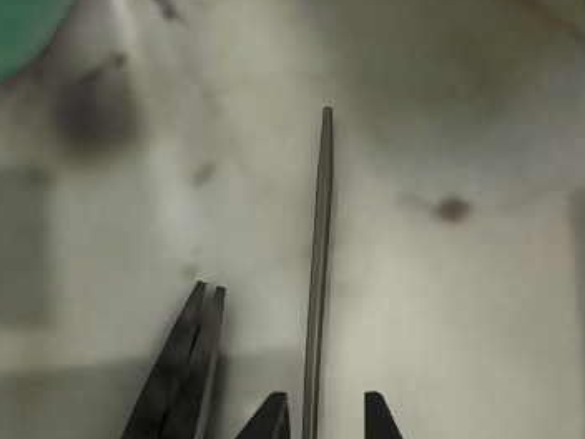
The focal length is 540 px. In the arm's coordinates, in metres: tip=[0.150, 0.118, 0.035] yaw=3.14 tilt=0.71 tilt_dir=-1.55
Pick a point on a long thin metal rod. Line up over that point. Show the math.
Long thin metal rod: at (309, 376)
Going straight down, the gripper lands at: (336, 398)
Offset right in the image ≈ -0.007 m
Offset up in the image ≈ 0.006 m
Image right, in the arm's axes = (cos(yaw), sin(yaw)) = (cos(3.14), sin(3.14)) = (-1.000, 0.002)
Image up, in the arm's axes = (-sin(yaw), cos(yaw)) = (-0.002, -1.000)
Move = offset right * image right + offset up * image up = -0.007 * (-1.000, 0.002) + 0.006 * (-0.002, -1.000) = (0.007, -0.006) m
Goal = tip + move = (0.150, 0.118) + (0.007, -0.006) = (0.157, 0.112) m
Distance to move = sqrt(0.007^2 + (-0.006)^2) = 0.009 m
Lined up already (within 0.02 m)? 0.009 < 0.02, so yes
